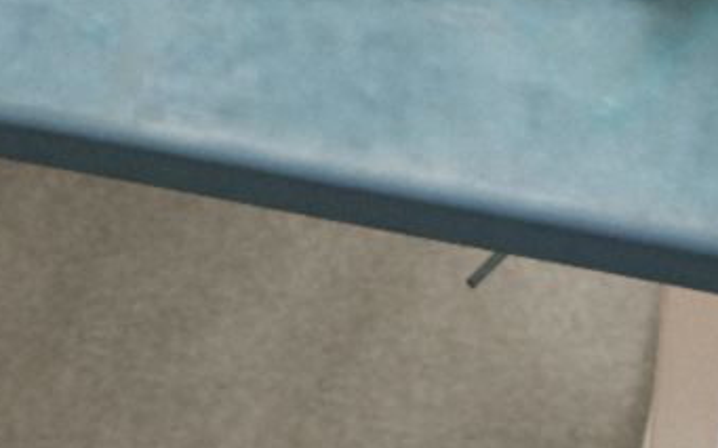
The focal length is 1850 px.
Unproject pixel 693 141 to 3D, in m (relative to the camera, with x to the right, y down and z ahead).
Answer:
(0.110, -0.027, 0.604)

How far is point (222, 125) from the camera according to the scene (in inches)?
24.52

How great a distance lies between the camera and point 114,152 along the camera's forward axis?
63.2 cm

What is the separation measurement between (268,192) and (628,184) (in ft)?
0.398

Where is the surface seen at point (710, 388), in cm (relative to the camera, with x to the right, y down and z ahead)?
(22.6, 10.6, 118.4)

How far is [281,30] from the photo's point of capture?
649 mm

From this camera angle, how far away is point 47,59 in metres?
0.647

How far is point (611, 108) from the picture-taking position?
2.020 ft

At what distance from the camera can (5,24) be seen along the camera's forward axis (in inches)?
25.98

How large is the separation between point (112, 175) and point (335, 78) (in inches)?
3.32

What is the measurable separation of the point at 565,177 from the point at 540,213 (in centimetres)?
1.5

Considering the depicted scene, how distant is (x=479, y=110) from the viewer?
2.032ft

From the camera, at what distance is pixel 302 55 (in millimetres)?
641

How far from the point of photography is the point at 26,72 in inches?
25.37

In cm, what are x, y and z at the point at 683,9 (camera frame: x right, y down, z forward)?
(11.4, -7.5, 64.3)
